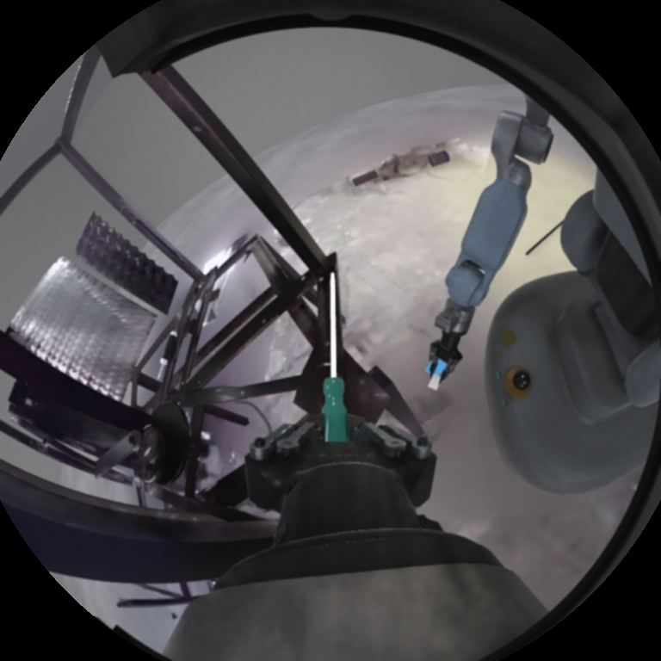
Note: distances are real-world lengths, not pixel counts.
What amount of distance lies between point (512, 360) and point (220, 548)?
57.1 cm

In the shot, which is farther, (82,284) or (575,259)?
(82,284)

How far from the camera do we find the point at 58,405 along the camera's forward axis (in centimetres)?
21.9

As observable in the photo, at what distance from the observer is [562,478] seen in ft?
0.94

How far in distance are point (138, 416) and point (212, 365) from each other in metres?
0.17

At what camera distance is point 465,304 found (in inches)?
19.76

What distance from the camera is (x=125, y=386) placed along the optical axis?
33.4 centimetres

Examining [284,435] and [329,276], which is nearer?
[284,435]

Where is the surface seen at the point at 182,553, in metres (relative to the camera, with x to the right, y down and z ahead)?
(-0.070, 0.105, 0.073)

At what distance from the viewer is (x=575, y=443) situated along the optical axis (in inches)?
11.67

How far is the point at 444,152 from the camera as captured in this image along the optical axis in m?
1.25

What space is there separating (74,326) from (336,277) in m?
0.44

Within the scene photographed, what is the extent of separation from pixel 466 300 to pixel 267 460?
515mm

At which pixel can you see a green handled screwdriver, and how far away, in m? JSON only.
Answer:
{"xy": [335, 416], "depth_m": 0.207}

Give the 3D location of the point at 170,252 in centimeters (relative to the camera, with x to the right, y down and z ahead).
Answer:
(-32.6, -15.9, 43.5)

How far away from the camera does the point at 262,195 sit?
256 mm

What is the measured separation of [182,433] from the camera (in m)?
0.27

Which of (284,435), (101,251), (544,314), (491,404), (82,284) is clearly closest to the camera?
(284,435)
